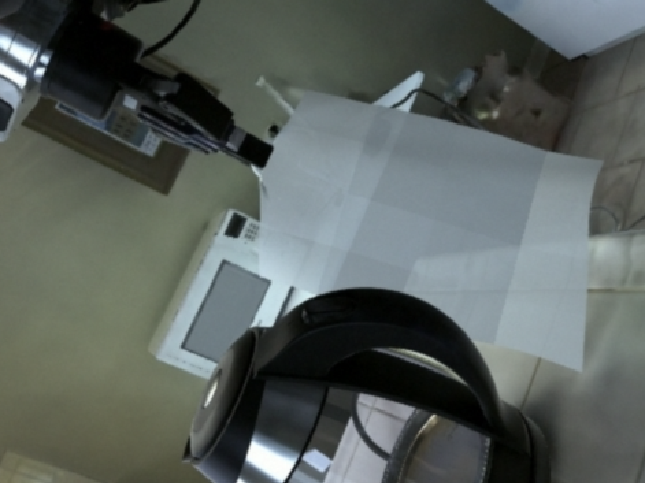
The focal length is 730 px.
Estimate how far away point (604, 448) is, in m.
0.51
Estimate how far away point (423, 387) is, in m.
0.51
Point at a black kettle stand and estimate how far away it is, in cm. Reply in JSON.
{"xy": [538, 437], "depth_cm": 56.0}
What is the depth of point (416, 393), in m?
0.50
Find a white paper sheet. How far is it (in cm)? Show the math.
Location: (455, 242)
Opposite edges: (260, 181), (588, 265)
Size in pixels = √((588 - 260)² + (265 - 181)²) = 339 px
Real size ≈ 28.3 cm
Depth = focal length × real size / size in pixels = 730 × 28.3 / 339 = 60.9 cm
